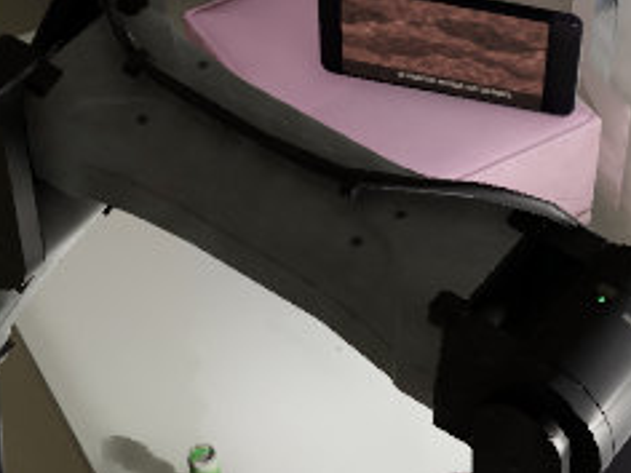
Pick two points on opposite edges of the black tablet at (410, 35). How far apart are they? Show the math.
Actual size ≈ 16.3 cm
Edge pixels: (318, 18), (580, 67)
Size in the image = √((580 − 318)² + (67 − 18)²) = 267 px
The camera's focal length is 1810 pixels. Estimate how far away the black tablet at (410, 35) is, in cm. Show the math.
Depth = focal length × actual size ÷ size in the image = 1810 × 16.3 ÷ 267 = 110.5 cm
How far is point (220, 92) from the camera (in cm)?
63.8
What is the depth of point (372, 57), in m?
1.120
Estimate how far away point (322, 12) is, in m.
1.102
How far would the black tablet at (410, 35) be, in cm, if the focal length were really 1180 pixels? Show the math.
Depth = focal length × actual size ÷ size in the image = 1180 × 16.3 ÷ 267 = 72.0 cm
